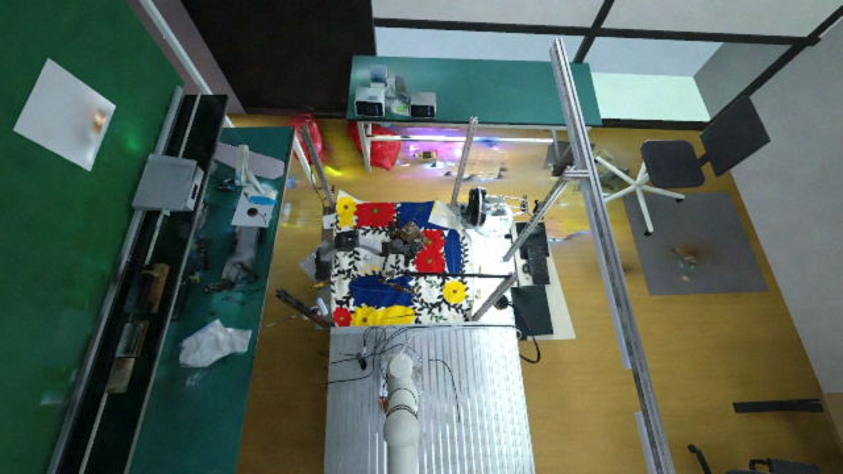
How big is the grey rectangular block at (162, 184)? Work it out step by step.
Real size ≈ 25.8 cm
Edge pixels: (141, 178), (188, 192)
Apparent size = √((188 − 141)² + (192 − 178)²) = 49 px
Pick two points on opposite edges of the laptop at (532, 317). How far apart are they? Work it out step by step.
Real size ≈ 29.3 cm
Edge pixels: (527, 285), (536, 335)
Apparent size = √((536 − 527)² + (335 − 285)²) = 51 px
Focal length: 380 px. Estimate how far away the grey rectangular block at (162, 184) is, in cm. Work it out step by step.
Depth = focal length × real size / apparent size = 380 × 25.8 / 49 = 200.1 cm
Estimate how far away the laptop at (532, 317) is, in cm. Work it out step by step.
Depth = focal length × real size / apparent size = 380 × 29.3 / 51 = 218.3 cm
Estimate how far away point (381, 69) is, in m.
2.747
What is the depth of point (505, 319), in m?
2.213
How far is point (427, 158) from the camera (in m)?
3.518
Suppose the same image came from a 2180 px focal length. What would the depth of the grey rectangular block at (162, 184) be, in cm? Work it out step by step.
Depth = focal length × real size / apparent size = 2180 × 25.8 / 49 = 1147.8 cm
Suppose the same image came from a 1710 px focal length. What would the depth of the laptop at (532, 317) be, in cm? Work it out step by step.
Depth = focal length × real size / apparent size = 1710 × 29.3 / 51 = 982.4 cm
